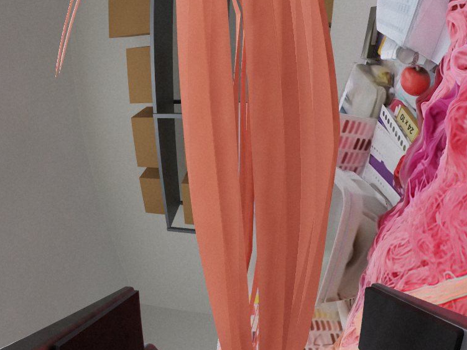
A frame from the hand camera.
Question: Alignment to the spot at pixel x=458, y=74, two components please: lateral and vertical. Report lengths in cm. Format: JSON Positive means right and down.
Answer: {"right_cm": 19.5, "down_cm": -16.8}

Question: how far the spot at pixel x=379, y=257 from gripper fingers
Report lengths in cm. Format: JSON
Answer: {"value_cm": 29.2}

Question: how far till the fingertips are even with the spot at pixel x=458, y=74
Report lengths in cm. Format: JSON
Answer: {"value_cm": 5.0}

